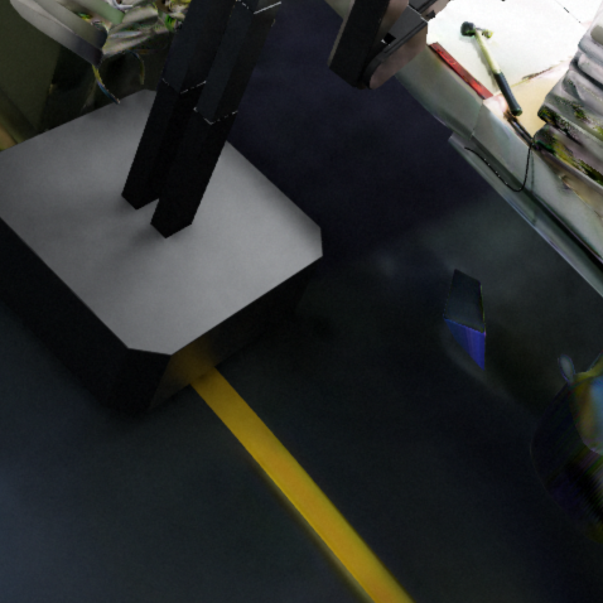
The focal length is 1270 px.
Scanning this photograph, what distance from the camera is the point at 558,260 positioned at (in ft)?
11.48

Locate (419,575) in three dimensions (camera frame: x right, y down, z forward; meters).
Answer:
(0.250, 0.575, 2.726)

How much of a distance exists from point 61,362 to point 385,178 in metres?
1.13

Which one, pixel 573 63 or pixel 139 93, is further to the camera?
pixel 139 93

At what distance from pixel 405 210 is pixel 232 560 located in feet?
3.91

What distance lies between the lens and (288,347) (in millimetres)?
2989

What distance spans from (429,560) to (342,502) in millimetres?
221

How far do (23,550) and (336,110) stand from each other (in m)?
1.62

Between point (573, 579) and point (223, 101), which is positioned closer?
point (223, 101)

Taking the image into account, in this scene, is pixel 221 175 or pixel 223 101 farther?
pixel 221 175

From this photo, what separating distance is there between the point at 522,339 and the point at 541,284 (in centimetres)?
22.6

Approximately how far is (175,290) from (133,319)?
127mm

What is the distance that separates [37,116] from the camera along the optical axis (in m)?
3.12

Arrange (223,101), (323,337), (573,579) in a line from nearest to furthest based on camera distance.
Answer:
(223,101)
(573,579)
(323,337)

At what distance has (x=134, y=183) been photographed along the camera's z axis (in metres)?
2.73

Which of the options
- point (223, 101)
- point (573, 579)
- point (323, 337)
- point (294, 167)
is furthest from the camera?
point (294, 167)

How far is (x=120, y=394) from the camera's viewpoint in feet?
8.69

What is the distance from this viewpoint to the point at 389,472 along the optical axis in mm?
2864

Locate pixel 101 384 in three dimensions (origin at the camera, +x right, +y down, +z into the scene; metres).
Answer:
(-0.409, 0.167, 2.651)

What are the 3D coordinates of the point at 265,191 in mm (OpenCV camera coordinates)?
(-83, -255, 2934)

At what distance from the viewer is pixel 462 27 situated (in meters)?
2.81

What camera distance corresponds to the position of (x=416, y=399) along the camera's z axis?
302.1cm

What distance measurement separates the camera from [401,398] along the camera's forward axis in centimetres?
300.8
